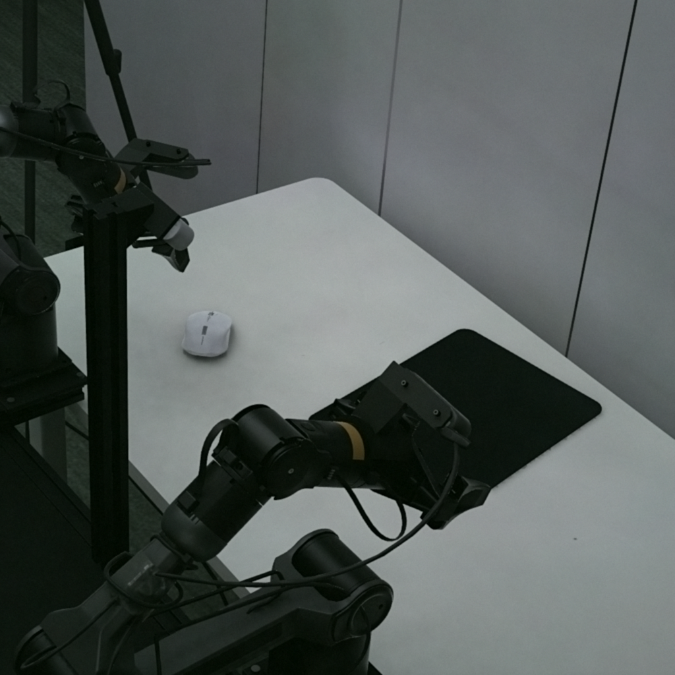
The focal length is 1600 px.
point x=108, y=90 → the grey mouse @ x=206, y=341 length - 3.2 ft
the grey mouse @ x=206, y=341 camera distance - 6.8 ft
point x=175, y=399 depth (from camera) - 6.6 ft
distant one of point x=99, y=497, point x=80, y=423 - Point x=80, y=423
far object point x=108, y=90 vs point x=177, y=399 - Point x=108, y=90
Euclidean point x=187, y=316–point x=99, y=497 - 1.7 ft
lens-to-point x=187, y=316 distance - 7.1 ft
